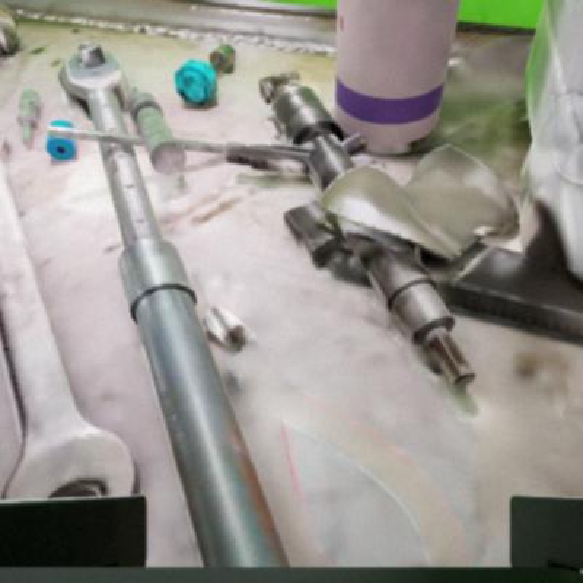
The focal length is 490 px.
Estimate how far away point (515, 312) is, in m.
0.22
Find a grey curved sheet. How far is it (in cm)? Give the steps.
Pixel: (448, 225)
Edge pixels: (357, 166), (511, 228)
Size in pixels = √((511 - 357)² + (228 - 166)²) = 166 px
True size ≈ 8.4 cm
Depth = focal length × true size / size in pixels = 490 × 8.4 / 166 = 24.8 cm
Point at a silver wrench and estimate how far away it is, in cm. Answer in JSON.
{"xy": [53, 402], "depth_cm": 19.8}
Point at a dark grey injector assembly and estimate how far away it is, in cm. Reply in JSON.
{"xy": [289, 99], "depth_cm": 28.8}
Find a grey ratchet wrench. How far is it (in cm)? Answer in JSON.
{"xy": [213, 452], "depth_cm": 16.2}
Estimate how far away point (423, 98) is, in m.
0.28
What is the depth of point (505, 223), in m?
0.25
